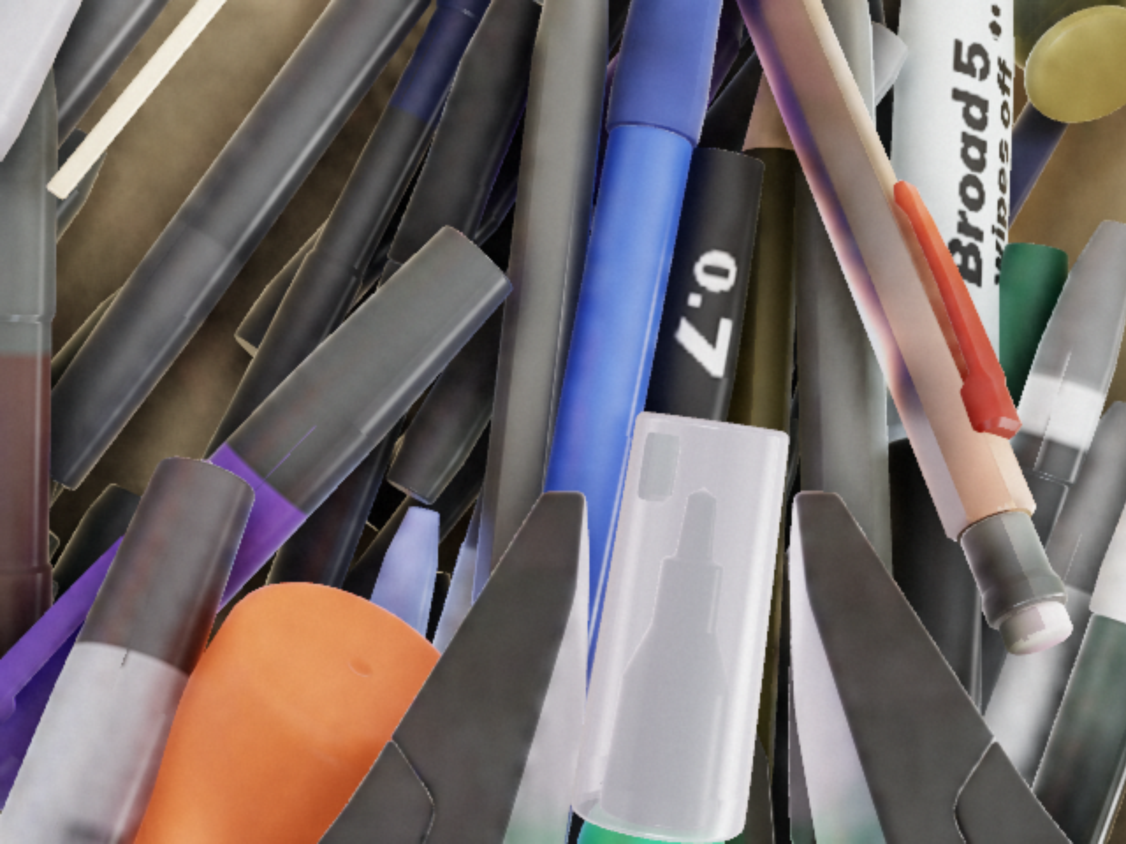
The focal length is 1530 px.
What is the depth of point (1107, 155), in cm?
21.4
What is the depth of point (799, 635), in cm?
13.7
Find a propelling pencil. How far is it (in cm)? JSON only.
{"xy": [972, 458], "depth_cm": 14.5}
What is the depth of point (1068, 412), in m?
0.171
